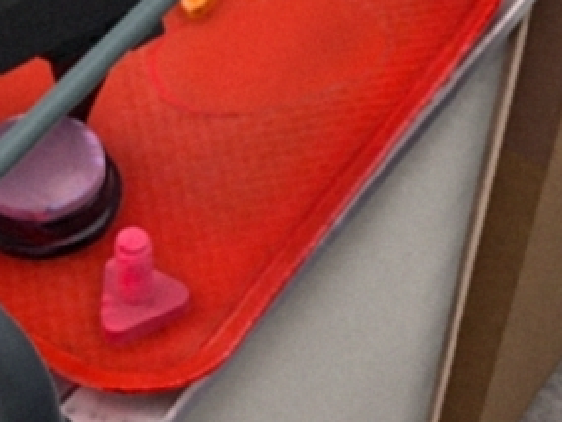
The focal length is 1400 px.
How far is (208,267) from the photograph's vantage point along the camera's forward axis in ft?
2.40

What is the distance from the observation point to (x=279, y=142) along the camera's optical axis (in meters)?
0.79

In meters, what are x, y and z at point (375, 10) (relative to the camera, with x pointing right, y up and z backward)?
(0.058, 0.123, -0.871)

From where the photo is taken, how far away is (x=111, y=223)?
0.74 metres

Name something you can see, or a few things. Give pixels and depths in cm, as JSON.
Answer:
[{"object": "pink toy screw", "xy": [125, 277], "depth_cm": 68.3}]

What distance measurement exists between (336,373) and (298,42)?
0.24m

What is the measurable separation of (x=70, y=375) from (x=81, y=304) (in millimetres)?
56

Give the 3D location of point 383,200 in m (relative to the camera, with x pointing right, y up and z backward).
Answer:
(0.063, 0.007, -0.866)

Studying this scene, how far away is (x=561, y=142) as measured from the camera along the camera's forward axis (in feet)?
3.51

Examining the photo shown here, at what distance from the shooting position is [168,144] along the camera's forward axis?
79.1cm

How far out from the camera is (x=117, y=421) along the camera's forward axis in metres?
0.68

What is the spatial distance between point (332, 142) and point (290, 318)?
0.11 meters

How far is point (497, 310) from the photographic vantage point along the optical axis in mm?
1216

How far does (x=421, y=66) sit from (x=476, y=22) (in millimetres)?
42

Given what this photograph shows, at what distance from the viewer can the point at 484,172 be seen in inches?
40.50
